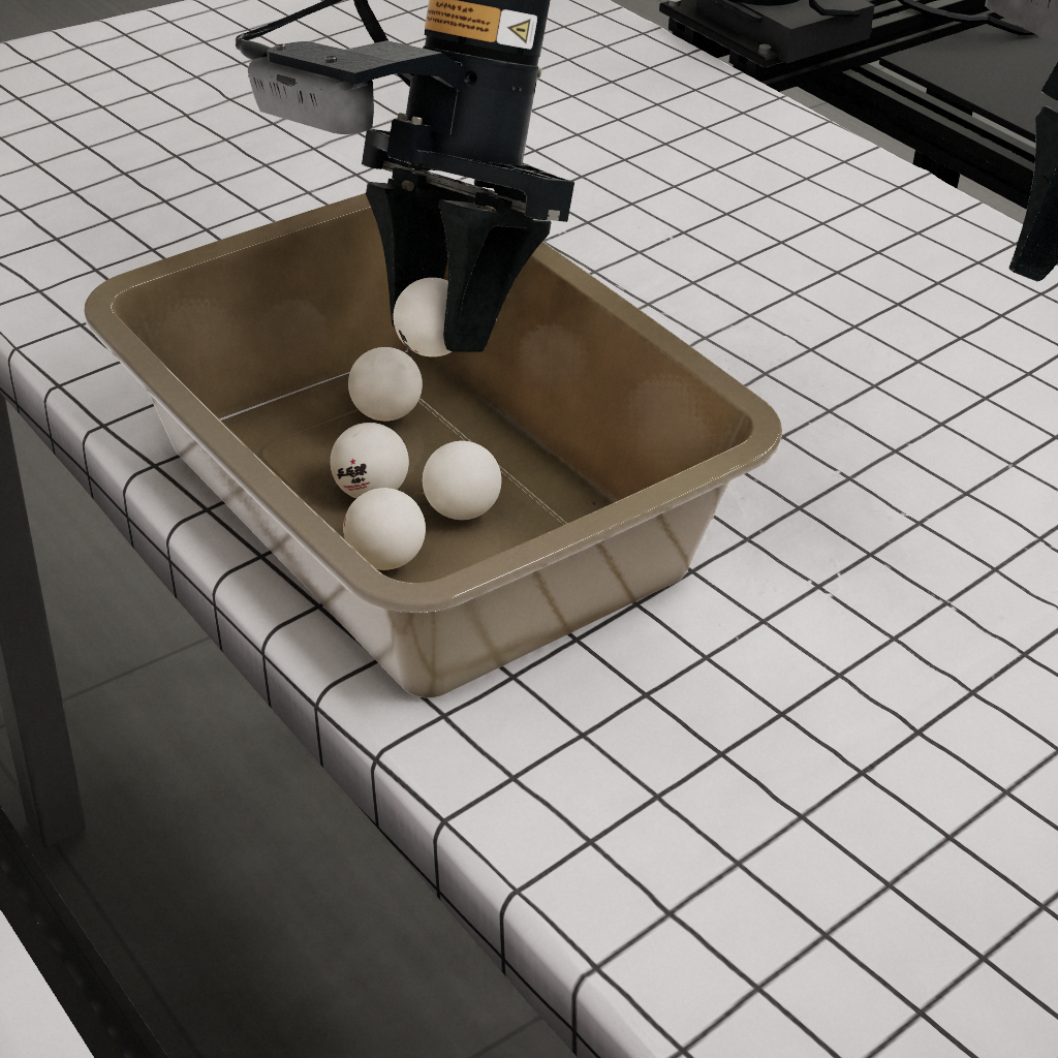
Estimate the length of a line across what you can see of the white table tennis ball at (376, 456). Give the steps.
Real size ~ 3.9 cm
Edges: (330, 466), (406, 450)
Size in pixels = sqrt((406 - 330)**2 + (466 - 450)**2) = 78 px
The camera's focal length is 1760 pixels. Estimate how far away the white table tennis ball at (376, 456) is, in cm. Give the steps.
Depth = focal length * real size / size in pixels = 1760 * 3.9 / 78 = 88.0 cm
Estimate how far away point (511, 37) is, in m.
0.826
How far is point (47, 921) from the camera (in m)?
1.574
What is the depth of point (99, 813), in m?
1.721
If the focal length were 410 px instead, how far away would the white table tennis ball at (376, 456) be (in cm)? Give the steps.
Depth = focal length * real size / size in pixels = 410 * 3.9 / 78 = 20.5 cm
